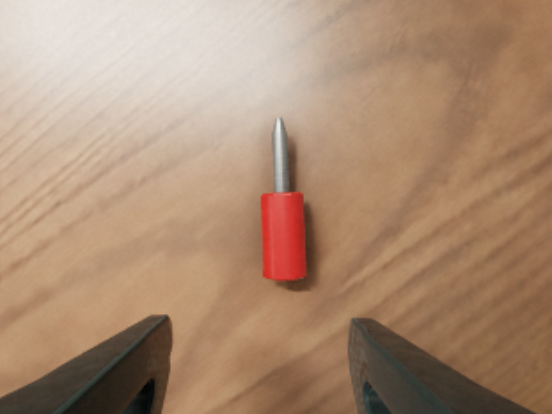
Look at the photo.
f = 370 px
What distance separates point 217,279 from the camera? Use inches. Digits only. -> 5.7
Work out how far point 18,2 is from the camera's viewpoint. Use inches. Digits only. -> 5.4
What's the camera's distance to the pin located at 283,208? Use inches. Digits only. -> 5.0
Depth reading at point 194,39? Use inches. Digits only. -> 5.5
Depth of point 229,393 from the viewer? Use inches. Digits only. -> 5.7
